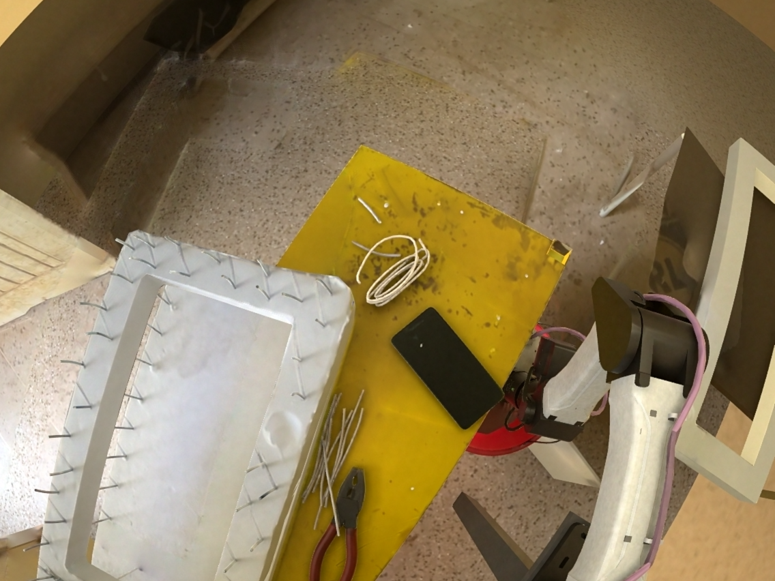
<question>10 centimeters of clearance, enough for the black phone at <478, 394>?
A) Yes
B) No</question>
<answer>A</answer>
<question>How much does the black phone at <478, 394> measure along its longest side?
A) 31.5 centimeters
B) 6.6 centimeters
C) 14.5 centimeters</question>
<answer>C</answer>
